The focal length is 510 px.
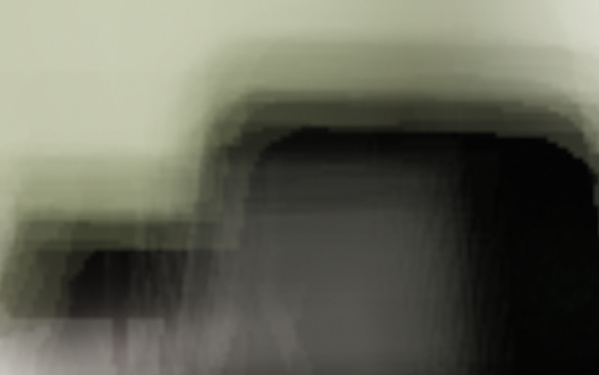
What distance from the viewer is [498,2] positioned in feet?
0.08

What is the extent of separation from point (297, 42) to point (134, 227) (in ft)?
0.04

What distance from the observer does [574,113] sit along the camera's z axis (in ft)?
0.08

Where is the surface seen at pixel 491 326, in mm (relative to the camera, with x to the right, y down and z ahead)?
(9, 6, 23)

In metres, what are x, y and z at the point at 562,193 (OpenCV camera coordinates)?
(0.012, 0.000, 0.024)

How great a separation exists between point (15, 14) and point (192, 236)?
1.4cm

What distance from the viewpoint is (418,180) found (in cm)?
2.4

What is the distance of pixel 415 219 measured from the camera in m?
0.02

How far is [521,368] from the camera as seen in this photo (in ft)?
0.07

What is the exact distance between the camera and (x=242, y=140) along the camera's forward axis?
0.02 metres

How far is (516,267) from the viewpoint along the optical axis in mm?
23

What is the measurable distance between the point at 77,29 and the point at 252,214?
13 millimetres

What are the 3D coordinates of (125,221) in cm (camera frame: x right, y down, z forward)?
(-0.8, 0.2, 2.4)

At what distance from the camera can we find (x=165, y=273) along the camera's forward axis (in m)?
0.02

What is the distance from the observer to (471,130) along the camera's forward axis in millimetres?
24
